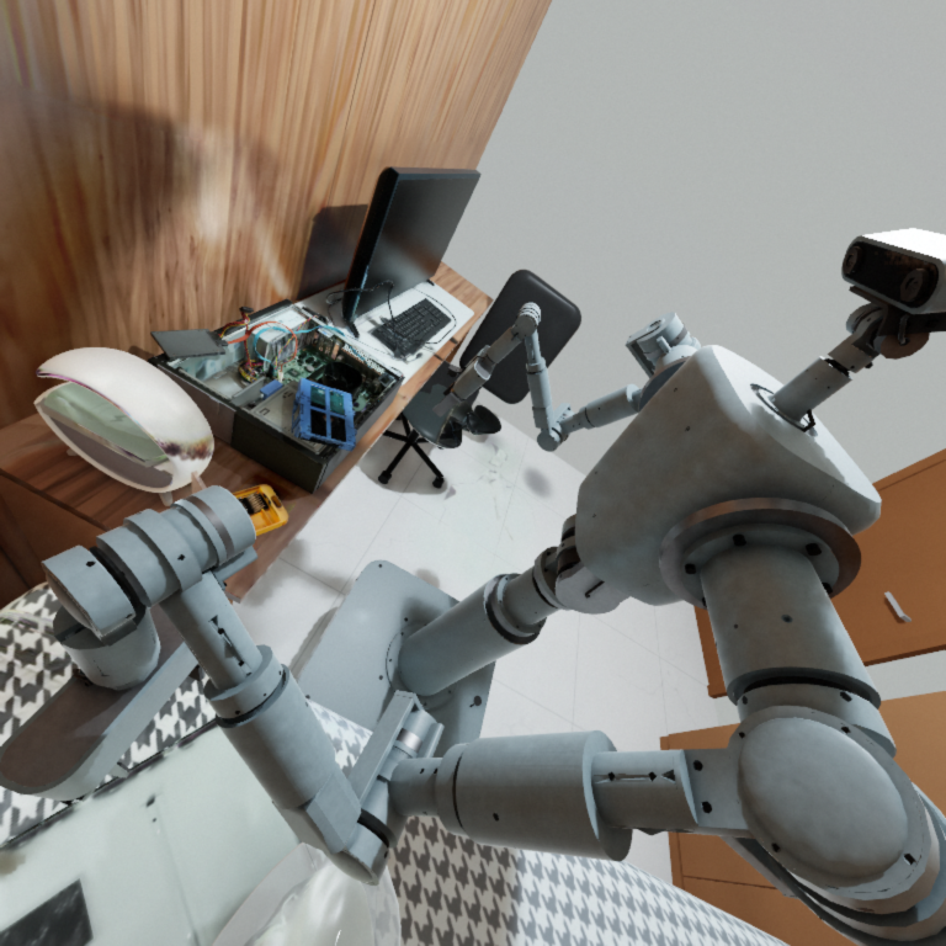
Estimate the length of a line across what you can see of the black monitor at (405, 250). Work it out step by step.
Real size ≈ 43.1 cm
Edges: (391, 299), (431, 167)
Size in pixels = √((431 − 391)² + (299 − 167)²) = 138 px
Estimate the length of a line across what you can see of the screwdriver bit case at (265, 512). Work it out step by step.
Real size ≈ 9.6 cm
Edges: (250, 487), (274, 528)
Size in pixels = √((274 − 250)² + (528 − 487)²) = 48 px
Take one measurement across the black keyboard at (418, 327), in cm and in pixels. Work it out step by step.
Real size ≈ 14.7 cm
Edges: (404, 310), (429, 339)
Size in pixels = √((429 − 404)² + (339 − 310)²) = 38 px
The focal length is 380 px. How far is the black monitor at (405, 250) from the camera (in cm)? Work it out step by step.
Depth = focal length × real size ÷ size in pixels = 380 × 43.1 ÷ 138 = 118.7 cm
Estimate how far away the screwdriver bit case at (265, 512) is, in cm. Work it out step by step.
Depth = focal length × real size ÷ size in pixels = 380 × 9.6 ÷ 48 = 76.0 cm
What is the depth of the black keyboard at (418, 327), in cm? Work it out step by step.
Depth = focal length × real size ÷ size in pixels = 380 × 14.7 ÷ 38 = 147.0 cm
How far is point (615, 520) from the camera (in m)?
0.506
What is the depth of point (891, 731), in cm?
123.1
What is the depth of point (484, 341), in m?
1.930
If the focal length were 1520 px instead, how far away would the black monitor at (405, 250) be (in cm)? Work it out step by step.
Depth = focal length × real size ÷ size in pixels = 1520 × 43.1 ÷ 138 = 474.7 cm
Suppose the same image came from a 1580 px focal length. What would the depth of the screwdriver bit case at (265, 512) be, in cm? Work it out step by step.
Depth = focal length × real size ÷ size in pixels = 1580 × 9.6 ÷ 48 = 316.0 cm
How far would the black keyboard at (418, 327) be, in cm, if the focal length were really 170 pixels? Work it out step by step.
Depth = focal length × real size ÷ size in pixels = 170 × 14.7 ÷ 38 = 65.8 cm
